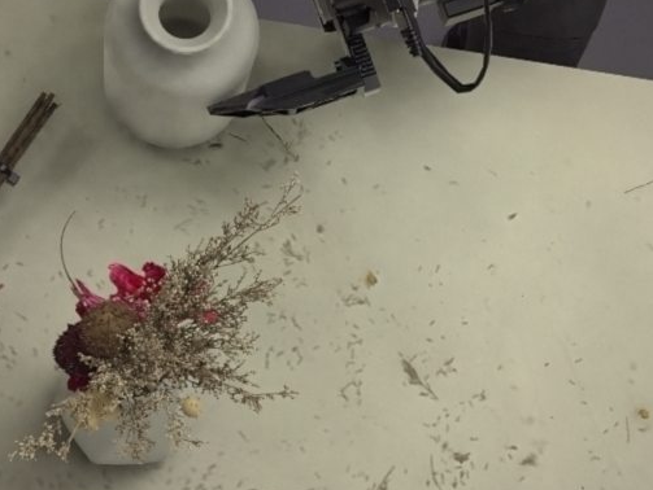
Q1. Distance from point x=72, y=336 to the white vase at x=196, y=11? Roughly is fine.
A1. In the real scene, the white vase at x=196, y=11 and point x=72, y=336 are separated by 27 cm, point to point.

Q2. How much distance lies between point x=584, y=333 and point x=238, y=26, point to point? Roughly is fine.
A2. The distance of point x=584, y=333 from point x=238, y=26 is about 26 cm.

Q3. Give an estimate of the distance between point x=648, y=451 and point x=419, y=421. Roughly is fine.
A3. Measured point to point, point x=648, y=451 and point x=419, y=421 are 12 cm apart.

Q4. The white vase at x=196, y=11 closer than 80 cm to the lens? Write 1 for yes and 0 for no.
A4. 0

